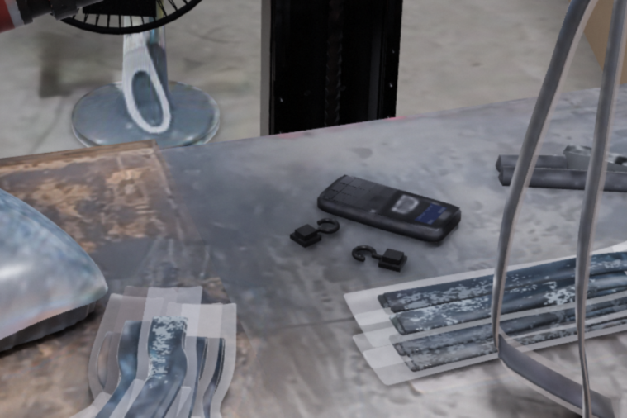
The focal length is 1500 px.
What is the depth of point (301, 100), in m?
1.59
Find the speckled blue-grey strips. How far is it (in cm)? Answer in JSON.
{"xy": [470, 311], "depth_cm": 111.4}
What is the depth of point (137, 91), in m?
2.86
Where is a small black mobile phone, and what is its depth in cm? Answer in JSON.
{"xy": [358, 194], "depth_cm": 124.8}
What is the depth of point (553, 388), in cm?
101.6
